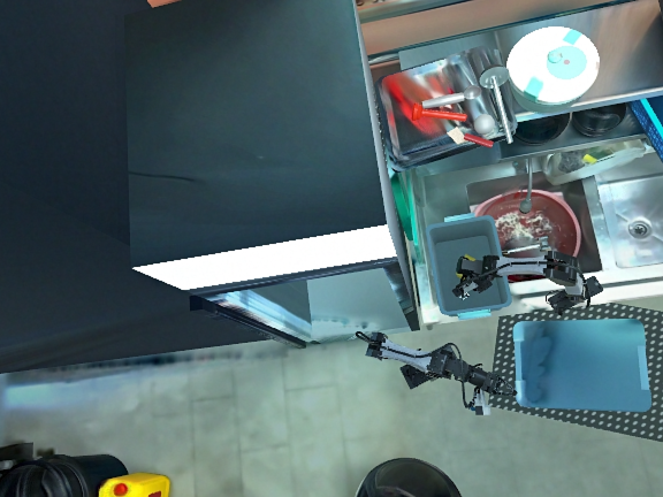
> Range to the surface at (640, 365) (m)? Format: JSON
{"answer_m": 1.76}
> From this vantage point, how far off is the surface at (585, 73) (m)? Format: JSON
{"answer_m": 1.62}
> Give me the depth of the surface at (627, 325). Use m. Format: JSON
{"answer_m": 1.80}
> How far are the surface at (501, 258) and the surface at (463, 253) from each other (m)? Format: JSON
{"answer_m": 0.38}
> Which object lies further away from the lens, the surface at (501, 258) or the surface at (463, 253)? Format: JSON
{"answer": "surface at (463, 253)"}
